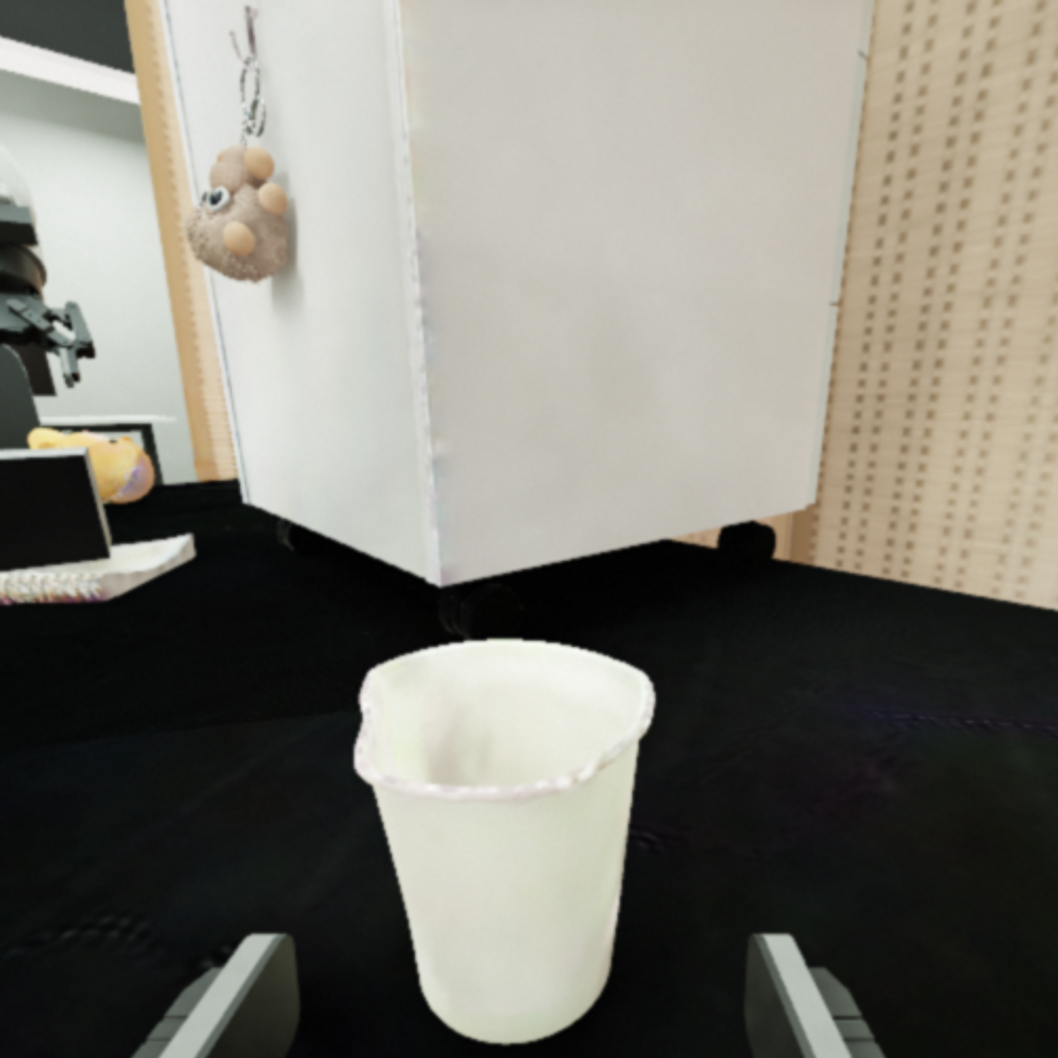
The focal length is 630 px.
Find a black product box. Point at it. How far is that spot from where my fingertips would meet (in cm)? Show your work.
Where the fingertips would meet: at (523, 952), depth ≈ 12.4 cm
Black product box: at (13, 530), depth ≈ 49.7 cm
Forward = object depth − fingertip depth = 49.7 − 12.4 = 37.3 cm
Right of the fingertips ≈ -43.2 cm
Down from the fingertips ≈ -12.9 cm
Straight-line distance = √(forward² + right² + down²) = √(37.3² + (-43.2)² + (-12.9)²) = 58.5 cm
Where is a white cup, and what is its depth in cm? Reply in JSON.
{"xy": [464, 789], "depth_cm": 11.4}
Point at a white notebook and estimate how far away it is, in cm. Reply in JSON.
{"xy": [108, 584], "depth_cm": 49.1}
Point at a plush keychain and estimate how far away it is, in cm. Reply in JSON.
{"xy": [228, 216], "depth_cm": 37.1}
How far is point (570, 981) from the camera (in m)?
0.149
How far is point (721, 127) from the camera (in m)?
0.391
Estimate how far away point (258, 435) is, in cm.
54.1
